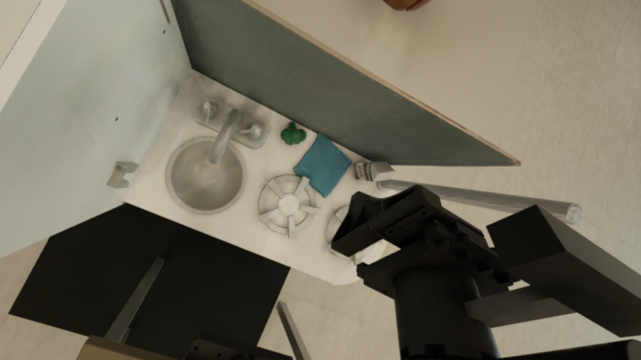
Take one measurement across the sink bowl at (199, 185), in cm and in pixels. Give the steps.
Real size ≈ 15.9 cm
Edges: (177, 204), (234, 147)
Size in the image = √((234 − 177)² + (204 − 147)²) = 81 px
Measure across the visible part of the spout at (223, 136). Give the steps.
Real size ≈ 9.6 cm
Edges: (211, 164), (237, 109)
Size in the image = √((237 − 211)² + (164 − 109)²) = 61 px
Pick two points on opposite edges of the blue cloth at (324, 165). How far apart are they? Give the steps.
Real size ≈ 10.1 cm
Edges: (307, 151), (340, 180)
Size in the image = √((340 − 307)² + (180 − 151)²) = 44 px
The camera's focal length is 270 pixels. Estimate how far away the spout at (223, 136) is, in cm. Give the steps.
Distance from the camera = focal length × real size / size in the image = 270 × 9.6 / 61 = 42.5 cm
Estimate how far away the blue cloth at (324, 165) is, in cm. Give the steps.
Distance from the camera = focal length × real size / size in the image = 270 × 10.1 / 44 = 62.0 cm
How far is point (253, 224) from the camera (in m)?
0.564
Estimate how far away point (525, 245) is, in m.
0.124
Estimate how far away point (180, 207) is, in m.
0.531
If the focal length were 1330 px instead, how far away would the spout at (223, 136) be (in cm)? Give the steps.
Distance from the camera = focal length × real size / size in the image = 1330 × 9.6 / 61 = 209.3 cm
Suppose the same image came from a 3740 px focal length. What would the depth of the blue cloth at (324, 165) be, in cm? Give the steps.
Distance from the camera = focal length × real size / size in the image = 3740 × 10.1 / 44 = 858.5 cm
